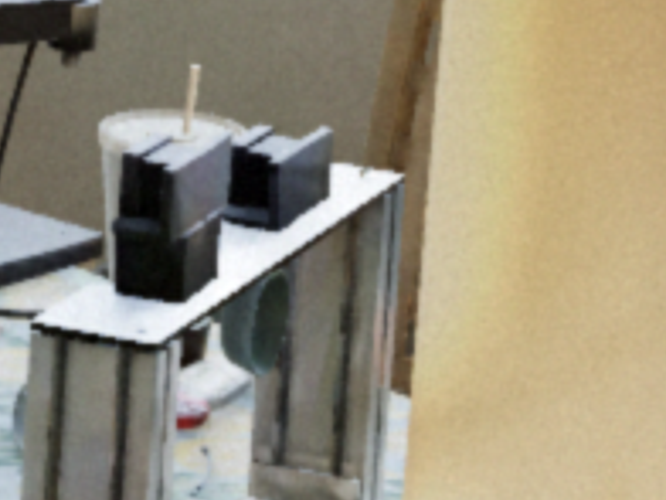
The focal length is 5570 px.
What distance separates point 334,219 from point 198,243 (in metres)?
0.20

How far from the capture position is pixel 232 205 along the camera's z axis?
346.0 centimetres

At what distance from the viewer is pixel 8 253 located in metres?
4.22

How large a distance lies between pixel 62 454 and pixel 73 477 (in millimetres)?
15

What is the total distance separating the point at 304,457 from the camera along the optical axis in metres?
3.62

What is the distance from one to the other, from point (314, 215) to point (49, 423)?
308 mm

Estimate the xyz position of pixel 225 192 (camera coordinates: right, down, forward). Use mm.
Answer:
(-64, -35, 3334)

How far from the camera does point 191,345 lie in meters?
4.01

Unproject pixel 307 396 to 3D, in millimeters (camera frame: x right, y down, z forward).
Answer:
(-16, 94, 3605)

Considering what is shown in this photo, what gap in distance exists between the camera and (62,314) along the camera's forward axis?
3.24m

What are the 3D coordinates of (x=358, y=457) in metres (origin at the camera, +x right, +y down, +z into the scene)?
(0.017, 0.134, 3.603)

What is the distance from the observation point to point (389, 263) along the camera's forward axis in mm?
3588

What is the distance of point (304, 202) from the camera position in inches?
136.57

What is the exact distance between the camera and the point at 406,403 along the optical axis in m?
4.00

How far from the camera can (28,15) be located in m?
2.79
